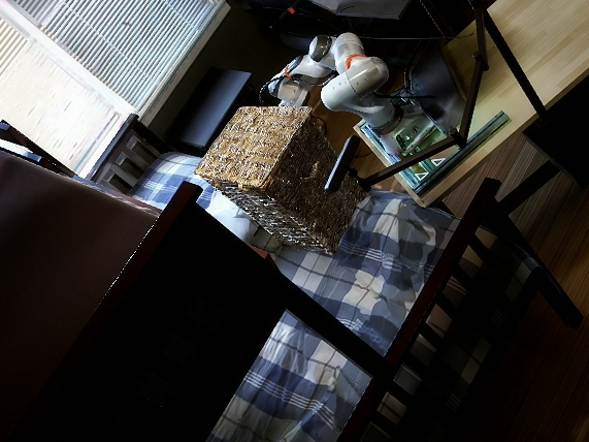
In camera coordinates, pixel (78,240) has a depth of 2.11m.
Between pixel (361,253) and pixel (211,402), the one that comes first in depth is pixel (211,402).
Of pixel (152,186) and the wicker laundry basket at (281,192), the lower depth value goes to the wicker laundry basket at (281,192).
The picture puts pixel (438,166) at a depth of 2.83m.
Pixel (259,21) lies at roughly 4.52m from the camera.
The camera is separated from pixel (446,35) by 3.19m.
